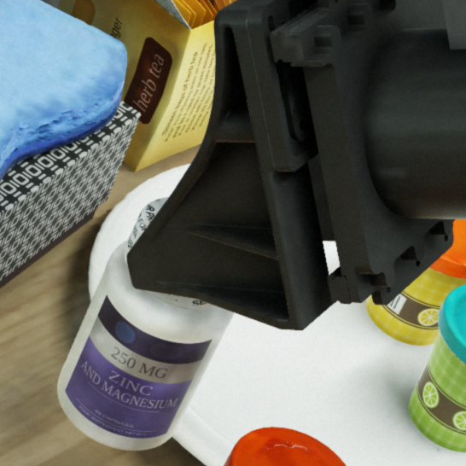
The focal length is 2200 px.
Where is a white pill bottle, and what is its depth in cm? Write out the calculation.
Position in the image: (153, 351)
Opposite edges: (81, 325), (199, 383)
Apparent size = √((199 − 81)² + (383 − 325)²) = 131 px
Real size ≈ 4.5 cm
Distance = focal length × real size / apparent size = 2200 × 4.5 / 131 = 75.6 cm
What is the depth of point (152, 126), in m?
0.95
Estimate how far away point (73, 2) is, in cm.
96.1
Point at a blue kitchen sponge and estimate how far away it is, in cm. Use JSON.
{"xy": [11, 107], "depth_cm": 83.4}
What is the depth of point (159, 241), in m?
0.70
